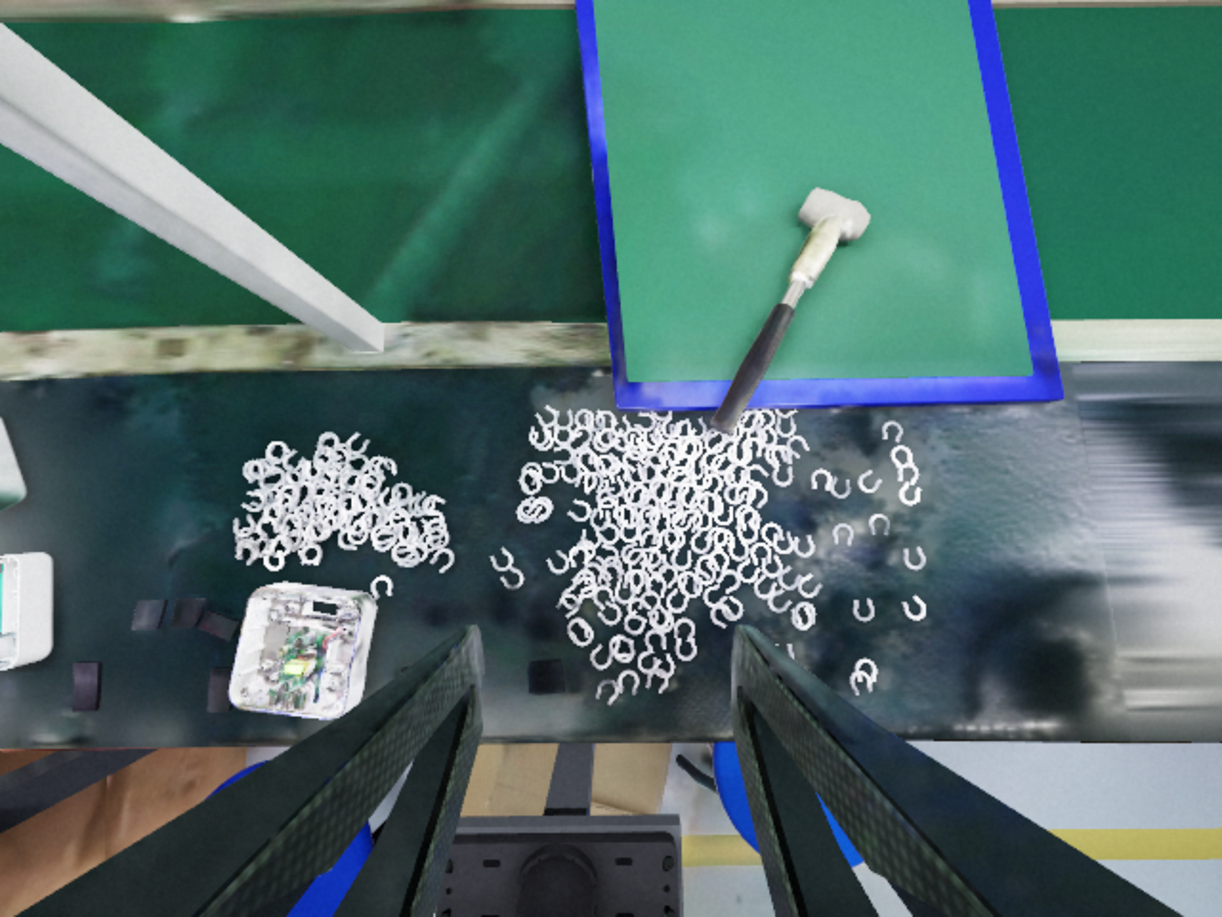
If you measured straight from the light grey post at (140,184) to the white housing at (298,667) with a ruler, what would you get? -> 343mm
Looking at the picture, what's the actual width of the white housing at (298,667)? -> 106mm
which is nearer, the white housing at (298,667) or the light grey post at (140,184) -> the light grey post
